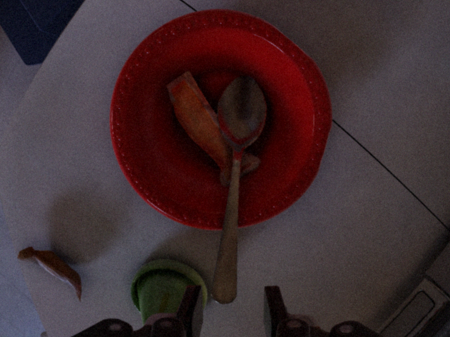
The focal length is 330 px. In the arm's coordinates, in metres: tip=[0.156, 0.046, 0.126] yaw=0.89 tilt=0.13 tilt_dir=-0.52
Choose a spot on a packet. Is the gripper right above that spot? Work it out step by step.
Packet: pixel (202, 133)
Spot straight below the gripper: (232, 253)
Offset right in the picture ≈ -0.022 m
Offset up in the picture ≈ 0.073 m
Picture right, in the arm's axes = (cos(yaw), sin(yaw)) = (cos(0.89), sin(0.89)) = (0.629, 0.777)
Picture up, in the arm's axes = (-sin(yaw), cos(yaw)) = (-0.777, 0.629)
Move = offset right * picture right + offset up * picture up = -0.022 * (0.629, 0.777) + 0.073 * (-0.777, 0.629) = (-0.071, 0.029) m
New position = tip + move = (0.156, 0.046) + (-0.071, 0.029) = (0.085, 0.075) m
Distance to move = sqrt((-0.071)^2 + 0.029^2) = 0.077 m
Lined up (within 0.02 m)? 0.077 >= 0.02, so no
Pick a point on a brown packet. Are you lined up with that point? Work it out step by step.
Brown packet: pixel (43, 261)
Spot straight below the gripper: (232, 253)
Offset right in the picture ≈ -0.170 m
Offset up in the picture ≈ -0.038 m
Picture right, in the arm's axes = (cos(yaw), sin(yaw)) = (cos(0.89), sin(0.89)) = (0.629, 0.777)
Picture up, in the arm's axes = (-sin(yaw), cos(yaw)) = (-0.777, 0.629)
Move = offset right * picture right + offset up * picture up = -0.170 * (0.629, 0.777) + (-0.038) * (-0.777, 0.629) = (-0.077, -0.156) m
New position = tip + move = (0.156, 0.046) + (-0.077, -0.156) = (0.079, -0.110) m
Distance to move = sqrt((-0.077)^2 + (-0.156)^2) = 0.174 m
Lined up (within 0.02 m)? 0.174 >= 0.02, so no
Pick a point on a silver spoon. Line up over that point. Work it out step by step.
Silver spoon: pixel (239, 133)
Spot straight below the gripper: (232, 253)
Offset right in the picture ≈ 0.006 m
Offset up in the picture ≈ 0.072 m
Picture right, in the arm's axes = (cos(yaw), sin(yaw)) = (cos(0.89), sin(0.89)) = (0.629, 0.777)
Picture up, in the arm's axes = (-sin(yaw), cos(yaw)) = (-0.777, 0.629)
Move = offset right * picture right + offset up * picture up = 0.006 * (0.629, 0.777) + 0.072 * (-0.777, 0.629) = (-0.052, 0.050) m
New position = tip + move = (0.156, 0.046) + (-0.052, 0.050) = (0.104, 0.096) m
Distance to move = sqrt((-0.052)^2 + 0.050^2) = 0.072 m
Lined up already (within 0.02 m)? 0.072 >= 0.02, so no
